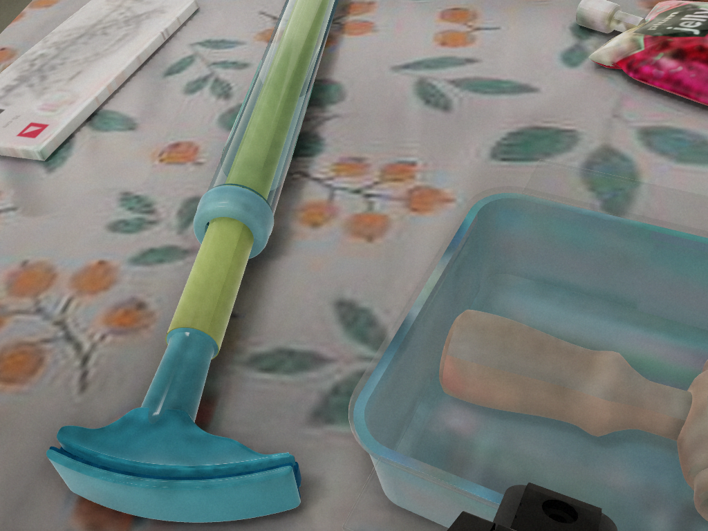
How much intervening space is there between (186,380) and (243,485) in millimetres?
46

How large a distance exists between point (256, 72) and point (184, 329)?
0.17 m

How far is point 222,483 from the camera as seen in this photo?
20.3cm

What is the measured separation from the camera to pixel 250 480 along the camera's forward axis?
0.667 feet

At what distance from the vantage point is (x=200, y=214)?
287 mm

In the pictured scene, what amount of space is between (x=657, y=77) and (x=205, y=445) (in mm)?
288

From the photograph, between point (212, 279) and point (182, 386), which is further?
point (212, 279)

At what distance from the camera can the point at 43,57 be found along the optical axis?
0.43 metres

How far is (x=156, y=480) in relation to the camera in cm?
20.5

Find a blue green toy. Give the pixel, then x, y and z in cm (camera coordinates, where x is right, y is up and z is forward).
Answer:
(287, 81), at (-3.2, 9.0, 35.1)

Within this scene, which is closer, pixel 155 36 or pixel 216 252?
pixel 216 252

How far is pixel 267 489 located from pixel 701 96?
282 mm

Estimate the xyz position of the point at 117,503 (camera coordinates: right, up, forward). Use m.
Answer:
(-0.071, -0.072, 0.217)

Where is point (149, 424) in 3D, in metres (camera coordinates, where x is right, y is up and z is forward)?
(-0.062, -0.049, 0.221)

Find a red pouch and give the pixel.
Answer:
(659,53)

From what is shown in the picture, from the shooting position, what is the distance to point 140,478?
20.6 cm

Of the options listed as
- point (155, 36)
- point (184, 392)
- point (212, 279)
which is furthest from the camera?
point (155, 36)

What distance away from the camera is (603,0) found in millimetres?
410

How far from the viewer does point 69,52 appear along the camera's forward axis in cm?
43.7
